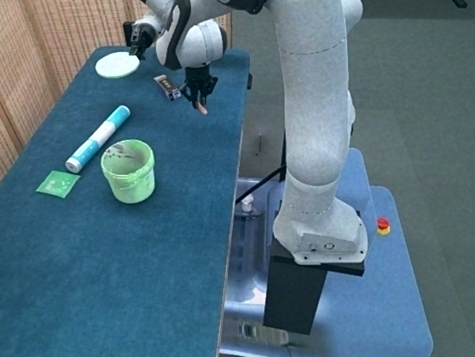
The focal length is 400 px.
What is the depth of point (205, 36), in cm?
98.4
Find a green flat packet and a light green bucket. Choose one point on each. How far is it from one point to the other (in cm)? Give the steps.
Green flat packet: pixel (55, 179), depth ≈ 119.5 cm
Light green bucket: pixel (133, 152), depth ≈ 115.6 cm
Difference in the image plane ≈ 25.6 cm
Depth difference = 119.5 − 115.6 = 3.9 cm
Distance = √(difference in the image plane² + depth difference²) = √(25.6² + 3.9²) = 25.9 cm
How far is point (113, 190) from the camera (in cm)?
110.3
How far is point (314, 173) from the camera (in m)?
0.68
